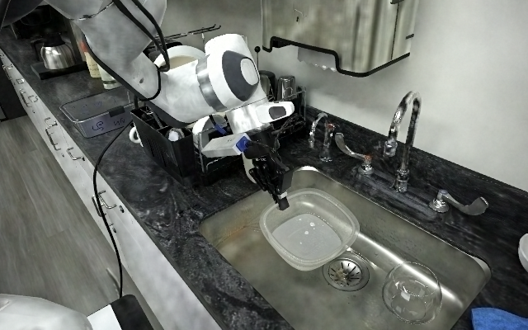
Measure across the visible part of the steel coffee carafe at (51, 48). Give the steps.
Actual size ≈ 19.4 cm
Edges: (45, 33), (60, 68)
Apparent size = √((60 − 45)² + (68 − 33)²) = 38 px
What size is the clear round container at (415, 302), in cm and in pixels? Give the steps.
Actual size ≈ 12.9 cm
Edges: (412, 262), (412, 324)
Apparent size = 324 − 262 = 62 px
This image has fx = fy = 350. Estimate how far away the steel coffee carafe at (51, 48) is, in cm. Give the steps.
Depth = focal length × actual size ÷ apparent size = 350 × 19.4 ÷ 38 = 178.7 cm
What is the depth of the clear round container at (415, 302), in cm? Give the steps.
Depth = focal length × actual size ÷ apparent size = 350 × 12.9 ÷ 62 = 72.8 cm
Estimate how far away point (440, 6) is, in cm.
71.1
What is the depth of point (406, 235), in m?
0.841
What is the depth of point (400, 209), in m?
0.836
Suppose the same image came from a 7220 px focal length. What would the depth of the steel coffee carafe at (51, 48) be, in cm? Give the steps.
Depth = focal length × actual size ÷ apparent size = 7220 × 19.4 ÷ 38 = 3686.0 cm
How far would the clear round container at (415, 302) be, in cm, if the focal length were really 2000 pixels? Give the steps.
Depth = focal length × actual size ÷ apparent size = 2000 × 12.9 ÷ 62 = 416.1 cm
